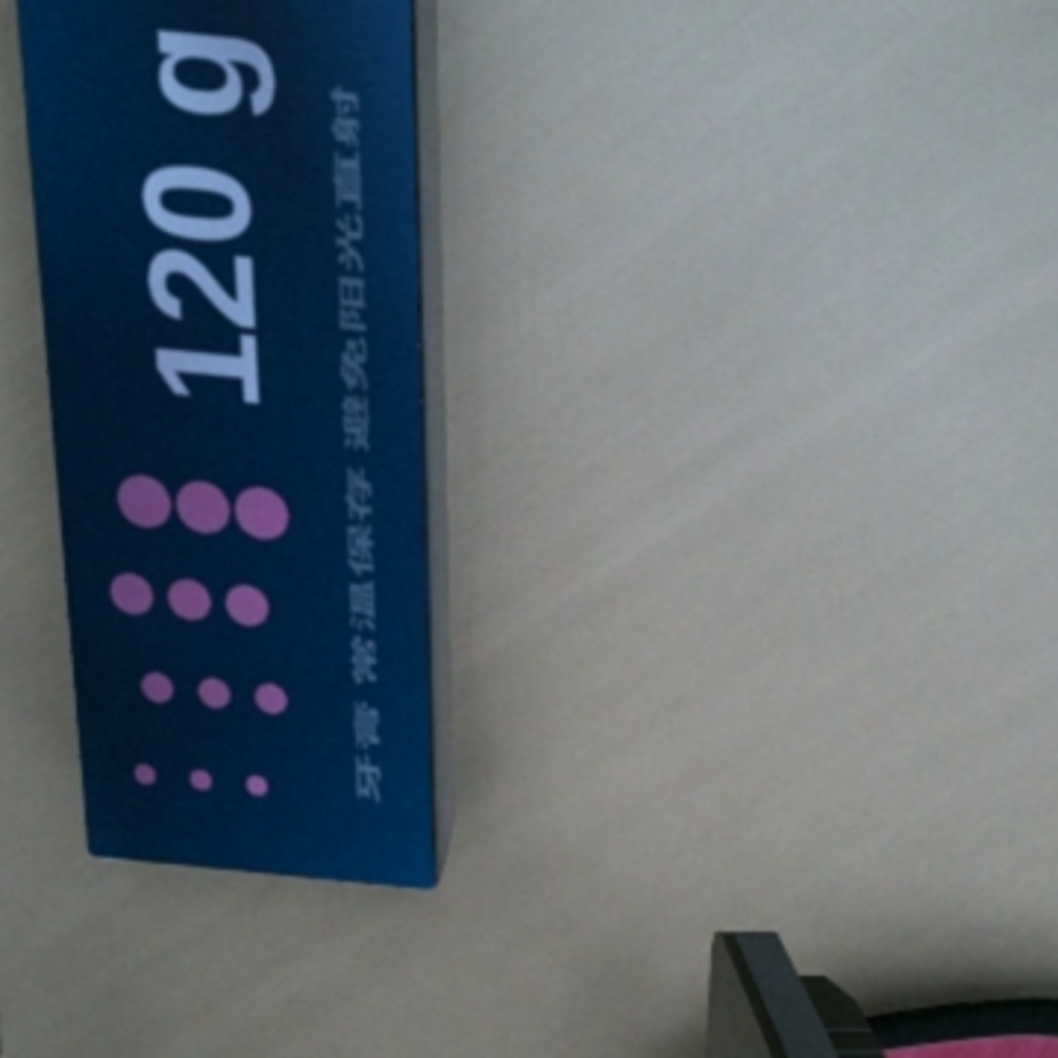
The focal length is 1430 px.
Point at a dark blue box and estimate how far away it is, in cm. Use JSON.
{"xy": [315, 245], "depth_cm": 21.0}
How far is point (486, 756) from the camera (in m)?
0.265
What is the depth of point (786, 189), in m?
0.241
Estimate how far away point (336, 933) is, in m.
0.274
